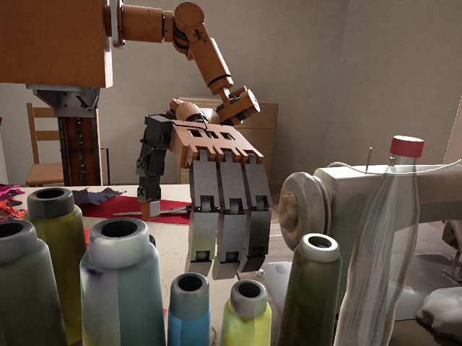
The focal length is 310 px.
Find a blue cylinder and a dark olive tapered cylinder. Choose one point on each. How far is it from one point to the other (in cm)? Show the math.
Blue cylinder: at (187, 303), depth ≈ 25.9 cm
Dark olive tapered cylinder: at (323, 274), depth ≈ 34.8 cm
Difference across the image ≈ 14.0 cm
Depth difference = 34.8 − 25.9 = 8.9 cm
Straight-line distance = √(difference across the image² + depth difference²) = √(14.0² + 8.9²) = 16.6 cm
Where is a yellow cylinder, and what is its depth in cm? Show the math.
Position in the image: (246, 305)
Opposite edges: (223, 312), (271, 312)
Size in pixels = 271 − 223 = 48 px
True size ≈ 4.5 cm
Distance from the camera = focal length × true size ÷ size in pixels = 310 × 4.5 ÷ 48 = 29.1 cm
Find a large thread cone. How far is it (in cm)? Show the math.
Position in the image: (110, 300)
Opposite edges: (80, 283), (160, 280)
Size in pixels = √((160 − 80)² + (283 − 280)²) = 80 px
True size ≈ 6.2 cm
Distance from the camera = focal length × true size ÷ size in pixels = 310 × 6.2 ÷ 80 = 24.0 cm
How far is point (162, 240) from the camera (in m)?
0.611
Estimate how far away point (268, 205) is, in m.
0.419
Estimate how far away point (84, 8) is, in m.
0.887
